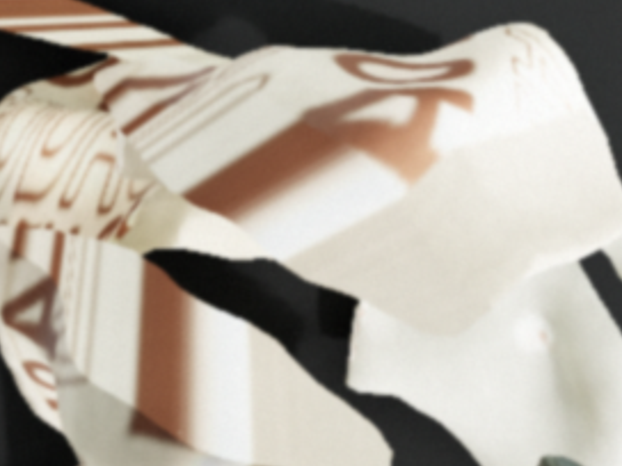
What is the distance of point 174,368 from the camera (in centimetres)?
8.9

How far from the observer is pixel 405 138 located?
8.7 centimetres

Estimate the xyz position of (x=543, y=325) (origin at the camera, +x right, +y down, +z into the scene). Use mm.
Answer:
(42, 17, 156)

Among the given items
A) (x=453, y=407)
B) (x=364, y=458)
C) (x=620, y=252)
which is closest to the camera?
(x=364, y=458)

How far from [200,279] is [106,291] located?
0.229 ft

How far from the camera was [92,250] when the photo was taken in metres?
0.10

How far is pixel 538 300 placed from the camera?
0.509 ft

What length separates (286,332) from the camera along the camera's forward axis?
0.17 meters

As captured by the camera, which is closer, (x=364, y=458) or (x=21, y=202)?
(x=364, y=458)

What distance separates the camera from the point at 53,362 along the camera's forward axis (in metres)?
0.09

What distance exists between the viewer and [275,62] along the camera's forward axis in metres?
0.09

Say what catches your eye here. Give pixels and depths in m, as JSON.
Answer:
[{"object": "cream printed cloth", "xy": [527, 186], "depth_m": 0.096}]

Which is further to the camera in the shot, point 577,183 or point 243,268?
point 243,268

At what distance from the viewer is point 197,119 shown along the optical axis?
93 millimetres

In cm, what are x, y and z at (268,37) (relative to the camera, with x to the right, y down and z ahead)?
(-0.8, -3.7, 15.9)

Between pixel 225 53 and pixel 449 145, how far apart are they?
0.08 m

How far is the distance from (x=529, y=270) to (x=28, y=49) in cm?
10.0
